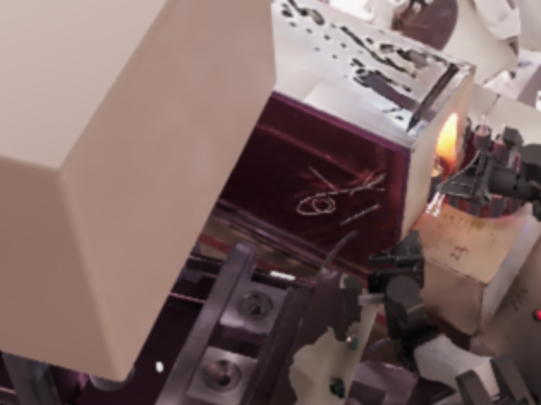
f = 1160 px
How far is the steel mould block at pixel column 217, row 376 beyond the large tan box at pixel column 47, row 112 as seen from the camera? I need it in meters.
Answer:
0.70
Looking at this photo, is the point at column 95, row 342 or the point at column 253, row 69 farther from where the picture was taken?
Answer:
point at column 253, row 69
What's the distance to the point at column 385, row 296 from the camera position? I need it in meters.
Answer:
2.05
